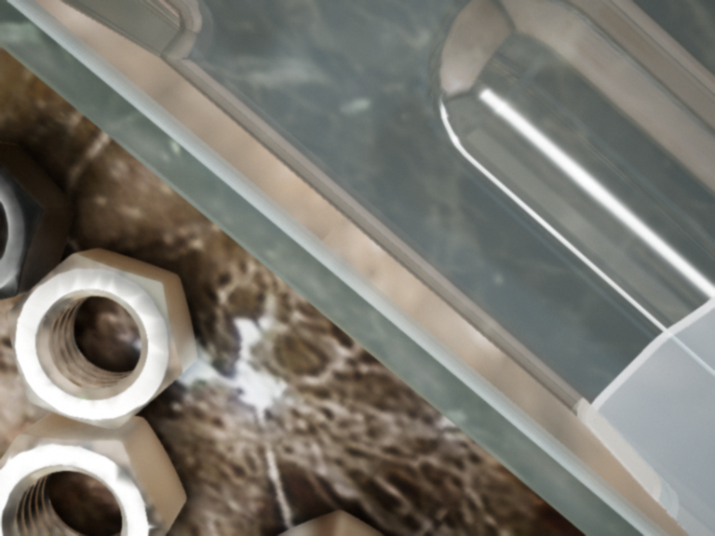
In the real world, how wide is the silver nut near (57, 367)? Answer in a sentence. That'd be about 2.5 cm.
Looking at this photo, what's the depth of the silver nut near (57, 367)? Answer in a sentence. It's roughly 9.6 cm from the lens.
